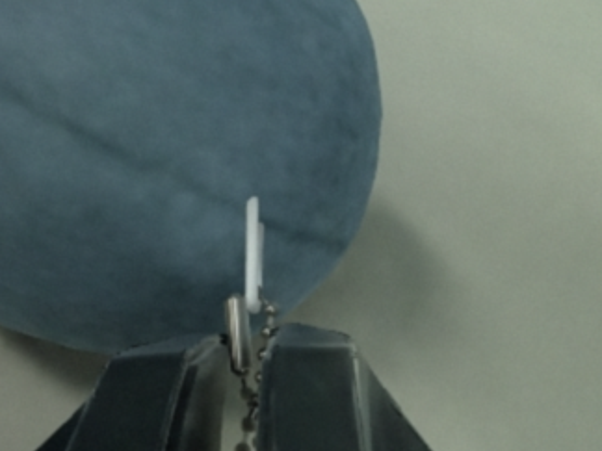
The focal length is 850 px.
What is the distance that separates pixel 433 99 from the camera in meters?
0.22

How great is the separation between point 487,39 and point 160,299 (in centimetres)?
16.4

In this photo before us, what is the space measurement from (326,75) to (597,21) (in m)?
0.19

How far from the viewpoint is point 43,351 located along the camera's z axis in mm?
139

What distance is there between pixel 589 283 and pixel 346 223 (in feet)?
0.29

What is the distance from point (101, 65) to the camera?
0.10 metres

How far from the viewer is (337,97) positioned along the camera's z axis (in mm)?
110

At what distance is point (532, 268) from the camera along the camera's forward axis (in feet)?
0.61

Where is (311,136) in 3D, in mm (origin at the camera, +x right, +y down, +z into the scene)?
(1, -11, 108)

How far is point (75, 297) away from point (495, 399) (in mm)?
87

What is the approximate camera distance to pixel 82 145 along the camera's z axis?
0.318 ft

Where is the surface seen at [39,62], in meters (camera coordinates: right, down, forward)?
(-0.029, -0.018, 0.095)

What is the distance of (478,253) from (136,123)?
0.11 metres

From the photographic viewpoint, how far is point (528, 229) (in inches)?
7.65

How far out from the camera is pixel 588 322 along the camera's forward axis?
0.18 meters

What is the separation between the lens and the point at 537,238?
19.3 cm

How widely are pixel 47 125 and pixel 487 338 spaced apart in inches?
4.08

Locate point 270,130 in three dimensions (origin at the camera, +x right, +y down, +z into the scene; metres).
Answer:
(-0.004, -0.011, 0.104)
